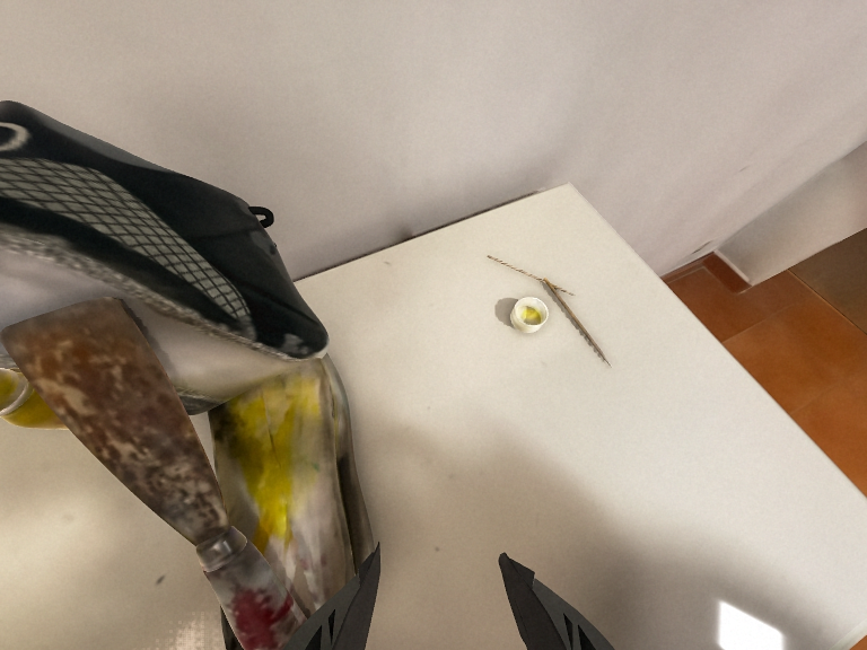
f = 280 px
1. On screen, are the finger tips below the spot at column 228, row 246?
yes
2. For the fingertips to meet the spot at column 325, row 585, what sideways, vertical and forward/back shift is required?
left: 7.2 cm, down: 7.1 cm, forward: 5.9 cm
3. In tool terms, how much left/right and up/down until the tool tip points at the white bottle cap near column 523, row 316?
right: 8.2 cm, up: 9.2 cm
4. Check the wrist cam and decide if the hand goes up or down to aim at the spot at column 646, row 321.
up
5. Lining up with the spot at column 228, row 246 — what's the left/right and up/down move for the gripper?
left: 12.1 cm, up: 13.4 cm
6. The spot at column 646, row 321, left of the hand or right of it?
right
